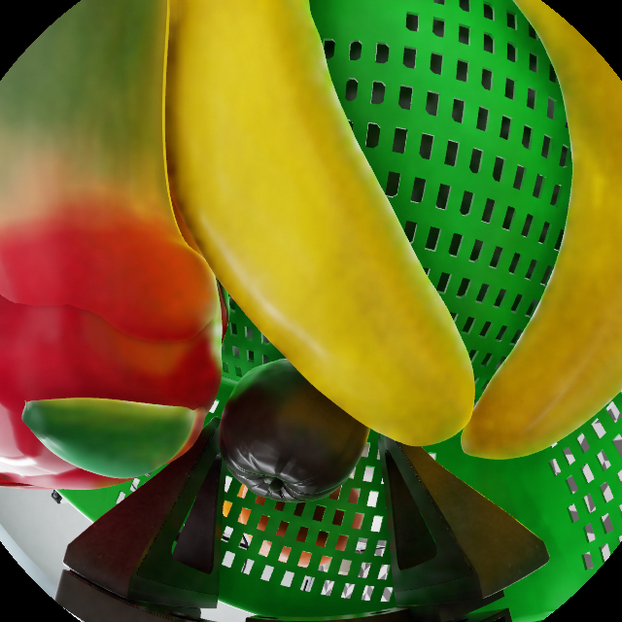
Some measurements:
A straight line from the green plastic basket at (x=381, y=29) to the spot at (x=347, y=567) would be 587 millimeters long.
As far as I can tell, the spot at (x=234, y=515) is 79 millimeters from the camera.
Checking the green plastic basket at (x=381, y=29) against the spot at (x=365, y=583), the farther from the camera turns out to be the spot at (x=365, y=583).
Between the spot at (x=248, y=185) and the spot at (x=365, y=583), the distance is 125 millimeters.
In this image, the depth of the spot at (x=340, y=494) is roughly 87 millimeters.
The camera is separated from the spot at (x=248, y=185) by 32 millimeters.
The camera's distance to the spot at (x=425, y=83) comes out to 43 millimeters.
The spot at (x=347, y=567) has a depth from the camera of 311 millimeters.
